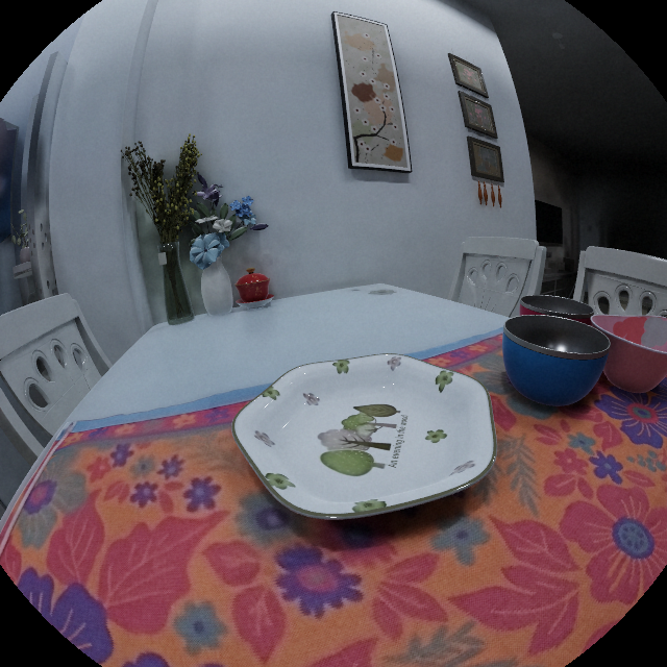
The direct distance between the white vase at <212, 293> and the artificial flowers at <213, 246> works out to 130 millimeters.
From the look of it, the green glass vase at <177, 288> is 676 millimeters from the camera.
Along the camera's viewing axis, the blue steel bowl at <575, 363> is 172 millimeters out.
